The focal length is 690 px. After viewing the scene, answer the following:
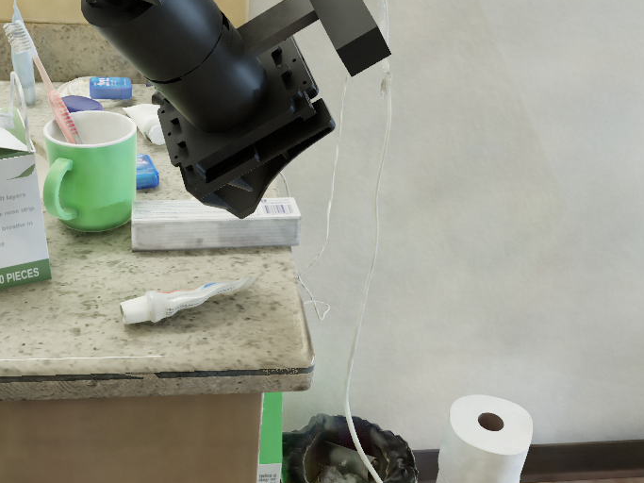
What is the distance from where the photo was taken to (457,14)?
95.3cm

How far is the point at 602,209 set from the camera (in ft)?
3.854

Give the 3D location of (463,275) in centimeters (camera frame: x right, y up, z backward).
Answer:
(24.1, -5.8, -120.3)

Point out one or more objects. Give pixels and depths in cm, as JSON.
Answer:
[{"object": "long white toothpaste box", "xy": [156, 219], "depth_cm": 56.4}, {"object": "face mask", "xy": [1, 117], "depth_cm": 50.0}, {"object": "blue floss box", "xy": [96, 83], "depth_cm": 83.2}, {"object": "green cup", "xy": [89, 173], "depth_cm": 55.5}]

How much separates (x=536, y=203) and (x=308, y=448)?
0.571 meters

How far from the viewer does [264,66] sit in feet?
1.368

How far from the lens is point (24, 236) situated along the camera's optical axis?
50.2 cm

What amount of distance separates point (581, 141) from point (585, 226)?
16.3cm

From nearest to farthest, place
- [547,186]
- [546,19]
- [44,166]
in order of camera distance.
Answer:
[44,166], [546,19], [547,186]

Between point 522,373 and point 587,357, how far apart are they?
127 millimetres

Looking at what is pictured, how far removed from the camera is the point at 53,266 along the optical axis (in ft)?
1.793

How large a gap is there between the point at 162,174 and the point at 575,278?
2.718 feet

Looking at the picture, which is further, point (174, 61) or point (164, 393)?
point (164, 393)

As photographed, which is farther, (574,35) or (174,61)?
(574,35)

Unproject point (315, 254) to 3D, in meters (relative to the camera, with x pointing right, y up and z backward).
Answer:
(-0.011, -0.020, -1.131)

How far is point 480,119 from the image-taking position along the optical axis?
1.047 metres

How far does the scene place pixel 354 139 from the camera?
103.0cm

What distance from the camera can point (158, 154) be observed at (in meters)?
0.738
